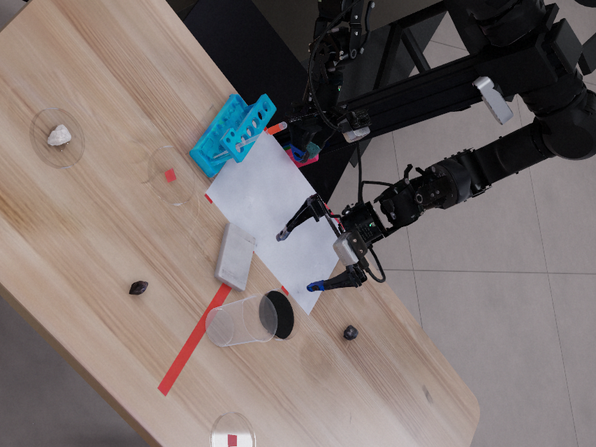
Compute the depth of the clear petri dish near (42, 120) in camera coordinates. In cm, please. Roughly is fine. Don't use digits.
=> One hundred sixty-seven centimetres
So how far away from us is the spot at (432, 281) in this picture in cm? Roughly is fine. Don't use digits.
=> Three hundred fifty-nine centimetres
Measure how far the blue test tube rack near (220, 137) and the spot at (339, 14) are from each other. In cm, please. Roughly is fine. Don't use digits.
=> Twenty-nine centimetres
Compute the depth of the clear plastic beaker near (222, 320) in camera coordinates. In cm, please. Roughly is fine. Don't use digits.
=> One hundred seventy-nine centimetres
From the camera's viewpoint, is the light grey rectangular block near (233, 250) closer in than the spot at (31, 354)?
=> Yes
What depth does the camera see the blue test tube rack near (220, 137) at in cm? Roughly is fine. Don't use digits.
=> One hundred ninety-two centimetres
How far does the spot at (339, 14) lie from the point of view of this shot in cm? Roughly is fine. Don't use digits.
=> One hundred eighty-one centimetres
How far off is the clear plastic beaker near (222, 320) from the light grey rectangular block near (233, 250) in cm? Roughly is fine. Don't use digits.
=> Fourteen centimetres
